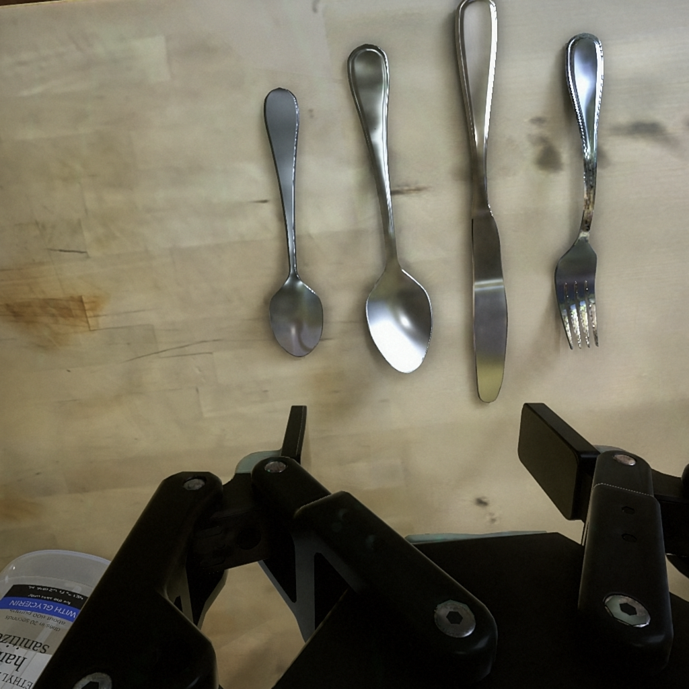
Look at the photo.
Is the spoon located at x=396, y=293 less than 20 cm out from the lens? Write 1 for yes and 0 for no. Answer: 0
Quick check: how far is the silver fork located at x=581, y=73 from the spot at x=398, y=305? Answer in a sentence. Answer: A string stretched from the silver fork located at x=581, y=73 to the spot at x=398, y=305 would measure 17.0 cm.
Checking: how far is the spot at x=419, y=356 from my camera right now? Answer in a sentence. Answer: The distance from the camera to the spot at x=419, y=356 is 29.9 cm.
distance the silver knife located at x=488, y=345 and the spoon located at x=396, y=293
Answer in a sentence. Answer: The silver knife located at x=488, y=345 and the spoon located at x=396, y=293 are 7.3 cm apart.
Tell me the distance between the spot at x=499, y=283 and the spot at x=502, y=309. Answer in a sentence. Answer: A straight line from the spot at x=499, y=283 to the spot at x=502, y=309 would be 1.8 cm long.
